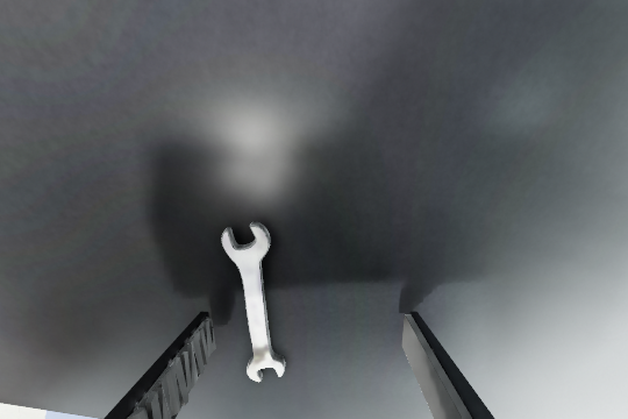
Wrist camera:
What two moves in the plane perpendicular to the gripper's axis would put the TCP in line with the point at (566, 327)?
right 17.0 centimetres, down 2.3 centimetres
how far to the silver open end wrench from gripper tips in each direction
left 2.8 centimetres, up 0.3 centimetres, forward 0.5 centimetres
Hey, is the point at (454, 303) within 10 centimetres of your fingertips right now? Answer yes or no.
yes
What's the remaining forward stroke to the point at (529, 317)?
2.5 centimetres
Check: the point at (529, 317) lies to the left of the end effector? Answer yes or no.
no
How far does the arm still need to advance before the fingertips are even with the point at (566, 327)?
3.0 centimetres
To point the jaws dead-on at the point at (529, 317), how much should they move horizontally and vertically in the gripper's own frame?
right 13.9 centimetres, down 1.2 centimetres
